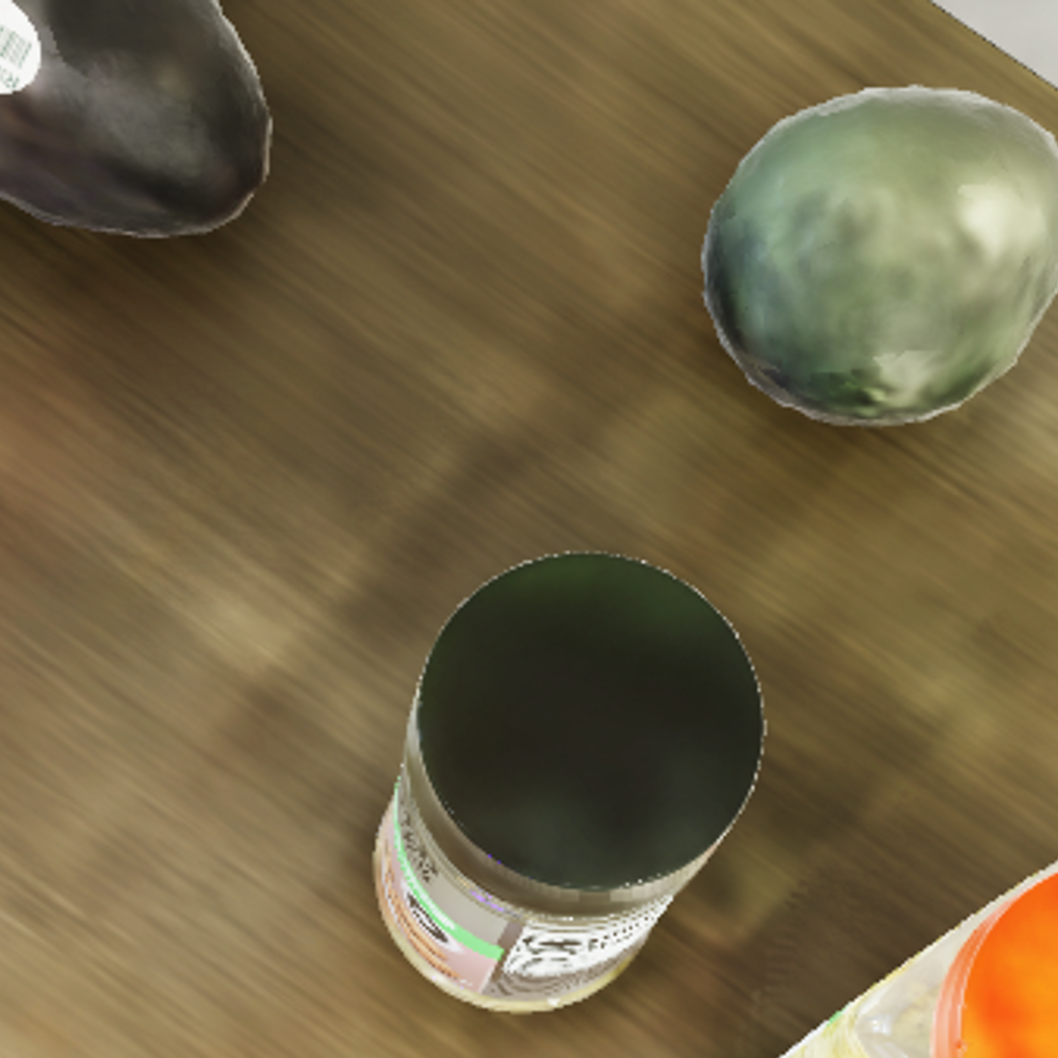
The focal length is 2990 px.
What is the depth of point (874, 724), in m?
0.593
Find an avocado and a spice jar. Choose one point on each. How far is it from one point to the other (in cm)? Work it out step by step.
Avocado: pixel (849, 305), depth ≈ 55.3 cm
Spice jar: pixel (442, 909), depth ≈ 51.2 cm
Gap in the image plane ≈ 13.1 cm
Depth gap = 55.3 − 51.2 = 4.1 cm
Distance = √(gap in the image plane² + depth gap²) = √(13.1² + 4.1²) = 13.7 cm
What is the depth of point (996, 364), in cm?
57.4
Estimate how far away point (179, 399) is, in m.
0.588
